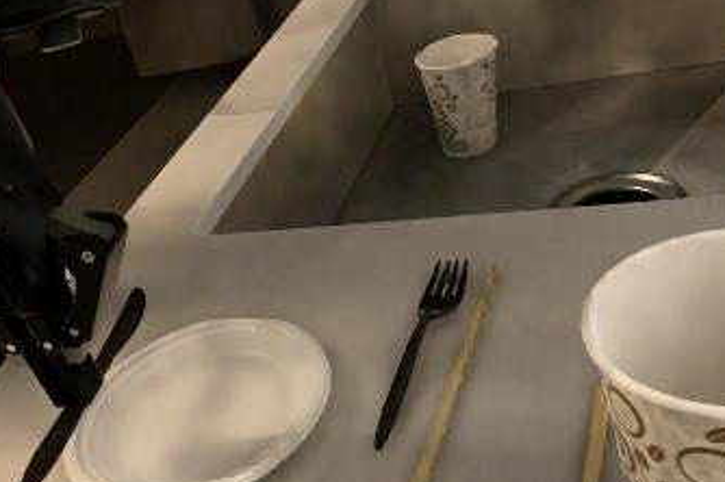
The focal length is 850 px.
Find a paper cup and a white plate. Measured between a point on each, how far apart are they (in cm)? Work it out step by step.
Paper cup: at (459, 116), depth: about 93.5 cm
White plate: at (226, 420), depth: about 46.4 cm
Difference in the image plane: about 37.8 cm
Depth difference = 93.5 - 46.4 = 47.1 cm
Total distance = sqrt(difference in the image plane^2 + depth difference^2) = sqrt(37.8^2 + 47.1^2) = 60.4 cm
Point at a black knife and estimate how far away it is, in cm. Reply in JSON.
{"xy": [57, 444], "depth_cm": 40.9}
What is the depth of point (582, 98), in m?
0.99
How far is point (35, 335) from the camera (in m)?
0.40
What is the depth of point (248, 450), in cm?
43.9
